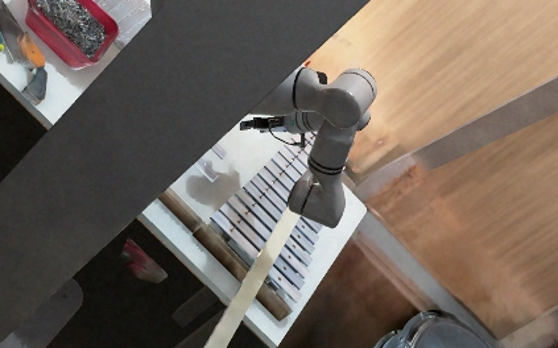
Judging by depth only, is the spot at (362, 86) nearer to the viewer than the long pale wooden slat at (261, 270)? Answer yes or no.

Yes

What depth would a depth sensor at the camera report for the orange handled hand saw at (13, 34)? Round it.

2.5 metres, roughly.

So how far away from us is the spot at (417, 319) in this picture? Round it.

Maybe 3.0 metres.

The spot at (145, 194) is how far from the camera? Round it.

Approximately 2.1 metres.

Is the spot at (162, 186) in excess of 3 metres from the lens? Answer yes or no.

No

